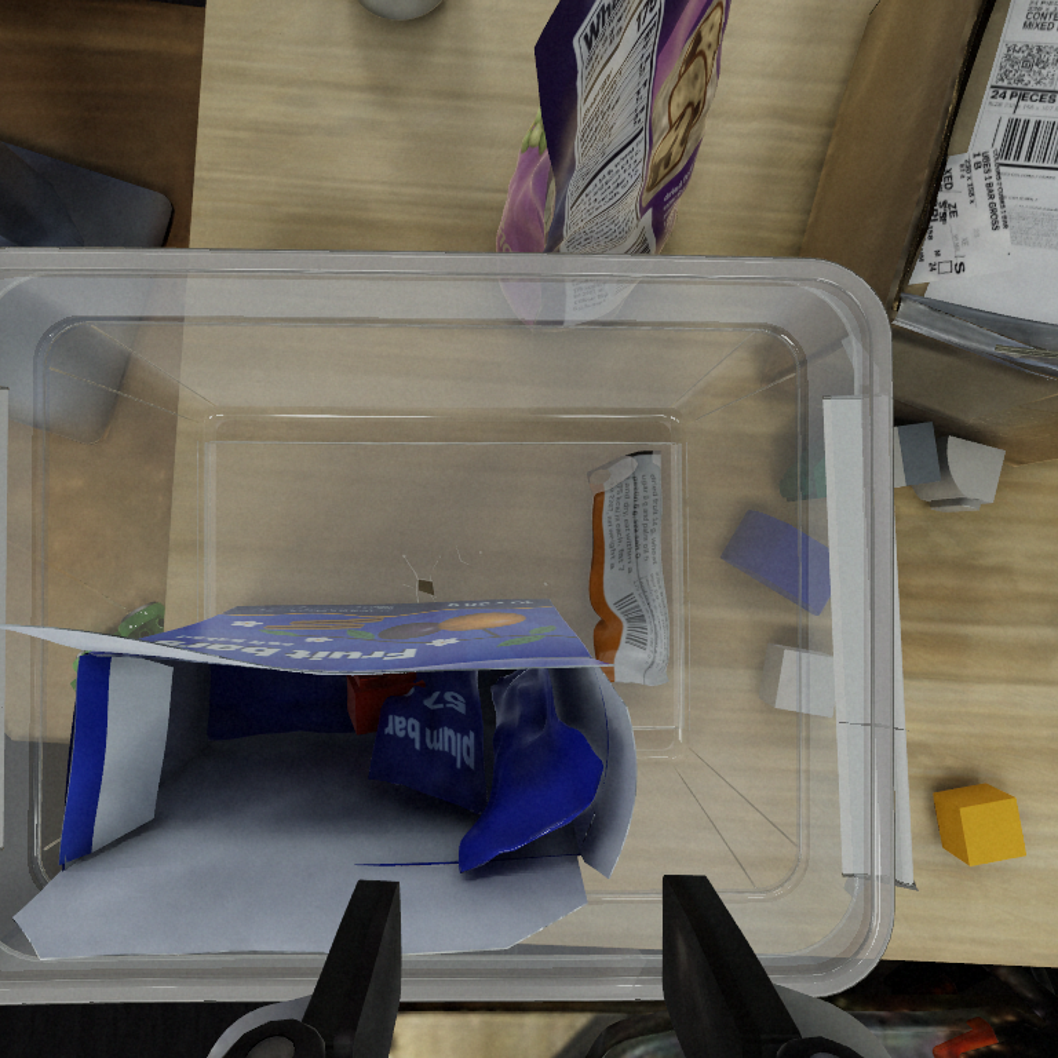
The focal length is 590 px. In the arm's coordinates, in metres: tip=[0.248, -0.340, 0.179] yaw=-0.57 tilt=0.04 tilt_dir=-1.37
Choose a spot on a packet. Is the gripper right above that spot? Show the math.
Packet: at (420, 730)
Where the gripper would land: (500, 666)
Gap right in the picture ≈ -0.036 m
Gap up in the picture ≈ -0.009 m
Picture right, in the arm's axes = (cos(yaw), sin(yaw)) = (cos(-0.57), sin(-0.57)) = (0.842, -0.540)
Picture up, in the arm's axes = (-sin(yaw), cos(yaw)) = (0.540, 0.842)
Move = gap right × picture right + gap up × picture up = -0.036 × (0.842, -0.540) + (-0.009) × (0.540, 0.842) = (-0.035, 0.012) m
Target = tip + move = (0.248, -0.340) + (-0.035, 0.012) = (0.213, -0.328) m
Distance to move = √((-0.035)² + 0.012²) = 0.037 m
Lined up (within 0.02 m)? 0.037 ≥ 0.02, so no
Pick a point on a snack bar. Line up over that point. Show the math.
Snack bar: at (631, 509)
Where the gripper would land: (500, 666)
Gap right in the picture ≈ 0.074 m
Gap up in the picture ≈ 0.089 m
Picture right, in the arm's axes = (cos(yaw), sin(yaw)) = (cos(-0.57), sin(-0.57)) = (0.842, -0.540)
Picture up, in the arm's axes = (-sin(yaw), cos(yaw)) = (0.540, 0.842)
Move = gap right × picture right + gap up × picture up = 0.074 × (0.842, -0.540) + 0.089 × (0.540, 0.842) = (0.110, 0.035) m
Target = tip + move = (0.248, -0.340) + (0.110, 0.035) = (0.358, -0.305) m
Distance to move = √(0.110² + 0.035²) = 0.115 m
Lined up already (within 0.02 m)? 0.115 ≥ 0.02, so no
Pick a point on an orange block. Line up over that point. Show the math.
Orange block: at (963, 814)
Where the gripper would land: (500, 666)
Gap right in the picture ≈ 0.249 m
Gap up in the picture ≈ -0.078 m
Picture right, in the arm's axes = (cos(yaw), sin(yaw)) = (cos(-0.57), sin(-0.57)) = (0.842, -0.540)
Picture up, in the arm's axes = (-sin(yaw), cos(yaw)) = (0.540, 0.842)
Move = gap right × picture right + gap up × picture up = 0.249 × (0.842, -0.540) + (-0.078) × (0.540, 0.842) = (0.168, -0.200) m
Target = tip + move = (0.248, -0.340) + (0.168, -0.200) = (0.416, -0.540) m
Distance to move = √(0.168² + (-0.200)²) = 0.261 m
Lined up already (within 0.02 m)? 0.261 ≥ 0.02, so no
